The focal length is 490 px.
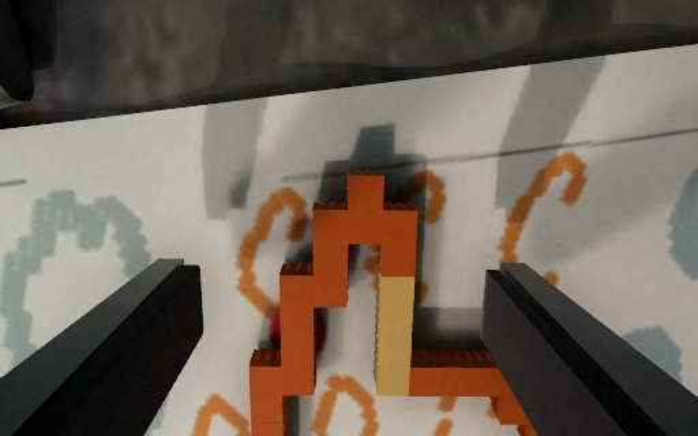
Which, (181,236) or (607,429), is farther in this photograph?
(181,236)

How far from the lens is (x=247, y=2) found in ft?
0.28

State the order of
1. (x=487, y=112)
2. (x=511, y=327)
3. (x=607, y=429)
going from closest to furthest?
(x=607, y=429)
(x=511, y=327)
(x=487, y=112)

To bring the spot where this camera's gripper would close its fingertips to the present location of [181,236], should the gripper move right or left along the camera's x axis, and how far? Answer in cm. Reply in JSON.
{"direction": "left", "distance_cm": 3.1}

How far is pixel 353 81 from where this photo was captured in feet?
0.29

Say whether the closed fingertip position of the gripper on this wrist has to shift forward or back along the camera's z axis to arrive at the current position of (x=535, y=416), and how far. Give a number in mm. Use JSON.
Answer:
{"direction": "back", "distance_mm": 22}

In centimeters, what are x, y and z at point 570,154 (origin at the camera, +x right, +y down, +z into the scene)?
(4.1, -1.2, 9.1)

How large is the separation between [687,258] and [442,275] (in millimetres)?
48

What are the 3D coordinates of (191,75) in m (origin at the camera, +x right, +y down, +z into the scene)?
(-0.029, -0.026, 0.089)

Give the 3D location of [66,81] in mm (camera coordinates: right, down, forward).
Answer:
(-51, -25, 89)

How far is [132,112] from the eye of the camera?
0.09 m

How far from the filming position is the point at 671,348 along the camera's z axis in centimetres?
10.1

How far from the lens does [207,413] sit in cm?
10.3

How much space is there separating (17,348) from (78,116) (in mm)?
49

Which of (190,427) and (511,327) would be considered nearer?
(511,327)

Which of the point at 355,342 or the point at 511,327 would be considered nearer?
the point at 511,327

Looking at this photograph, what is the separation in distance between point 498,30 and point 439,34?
0.034ft

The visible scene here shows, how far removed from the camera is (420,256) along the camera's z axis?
9.6 centimetres

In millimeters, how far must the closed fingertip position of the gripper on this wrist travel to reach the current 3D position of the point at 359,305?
17

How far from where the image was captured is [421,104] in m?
0.09

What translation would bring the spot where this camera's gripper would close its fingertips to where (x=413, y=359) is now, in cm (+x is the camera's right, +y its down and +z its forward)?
(1.4, 1.4, 1.4)

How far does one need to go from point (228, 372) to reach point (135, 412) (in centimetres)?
4.7

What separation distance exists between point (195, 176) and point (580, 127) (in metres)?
0.07

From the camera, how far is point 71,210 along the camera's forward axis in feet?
0.30

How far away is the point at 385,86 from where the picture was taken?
8.7 centimetres

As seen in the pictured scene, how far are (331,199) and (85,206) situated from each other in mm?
46

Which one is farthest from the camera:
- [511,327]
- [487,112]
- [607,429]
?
[487,112]
